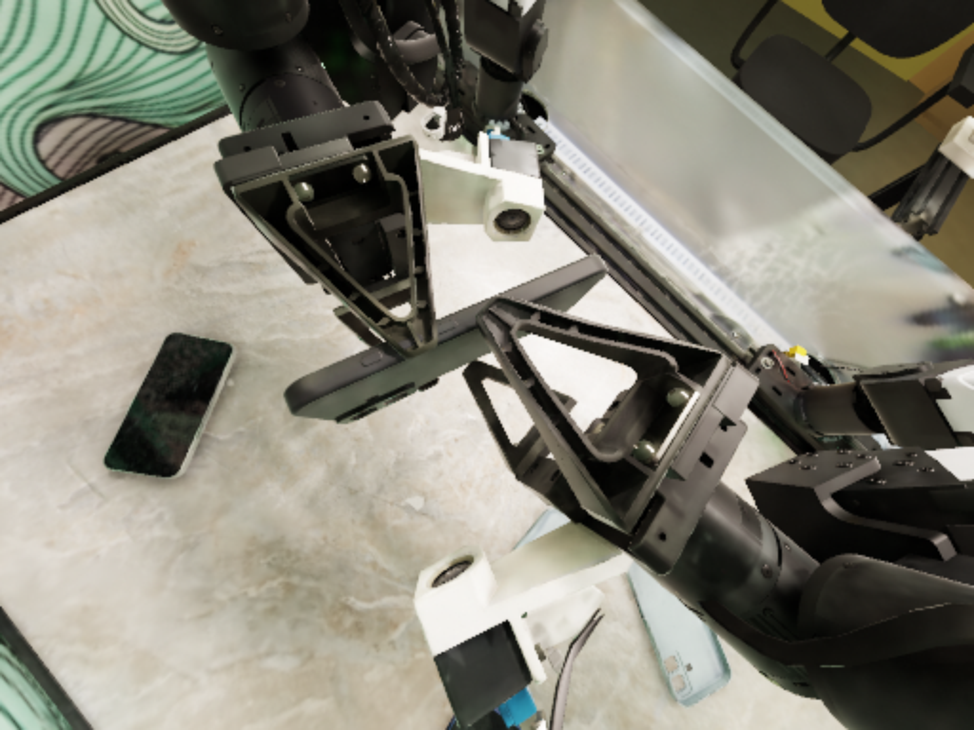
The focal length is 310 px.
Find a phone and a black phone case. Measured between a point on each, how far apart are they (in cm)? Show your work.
Phone: at (177, 411), depth ≈ 31.7 cm
Black phone case: at (459, 335), depth ≈ 12.0 cm
Gap in the image plane ≈ 31.6 cm
Depth gap = 31.7 − 12.0 = 19.7 cm
Distance = √(gap in the image plane² + depth gap²) = √(31.6² + 19.7²) = 37.2 cm
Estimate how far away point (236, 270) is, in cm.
37.0
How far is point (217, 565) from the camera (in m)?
0.300
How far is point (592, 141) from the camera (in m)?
0.498
